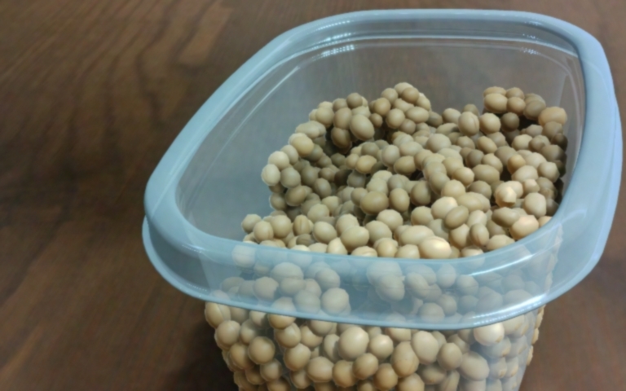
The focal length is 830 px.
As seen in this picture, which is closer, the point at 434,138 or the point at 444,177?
the point at 444,177

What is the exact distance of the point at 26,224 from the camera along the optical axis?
35.4 centimetres

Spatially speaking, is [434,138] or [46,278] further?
[46,278]

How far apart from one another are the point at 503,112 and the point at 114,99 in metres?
0.242

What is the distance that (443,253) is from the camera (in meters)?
0.208

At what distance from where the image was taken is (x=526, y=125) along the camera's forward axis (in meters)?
0.283

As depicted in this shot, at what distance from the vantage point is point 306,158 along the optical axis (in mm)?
299

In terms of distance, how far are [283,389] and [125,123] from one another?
0.245 metres

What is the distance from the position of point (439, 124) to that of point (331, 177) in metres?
0.050

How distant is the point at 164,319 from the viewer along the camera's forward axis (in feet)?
0.952

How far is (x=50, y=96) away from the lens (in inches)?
18.44

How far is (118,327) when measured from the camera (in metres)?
0.289

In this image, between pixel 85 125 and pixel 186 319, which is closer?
pixel 186 319

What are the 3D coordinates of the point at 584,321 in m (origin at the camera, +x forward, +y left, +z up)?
(0.268, -0.088, -0.041)

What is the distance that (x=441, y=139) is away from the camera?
0.265 metres

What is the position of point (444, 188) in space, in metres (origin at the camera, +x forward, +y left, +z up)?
(0.230, -0.036, 0.002)

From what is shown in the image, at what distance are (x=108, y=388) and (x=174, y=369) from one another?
0.069 ft

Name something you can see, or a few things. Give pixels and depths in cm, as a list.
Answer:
- beans (254, 366): 21.9 cm
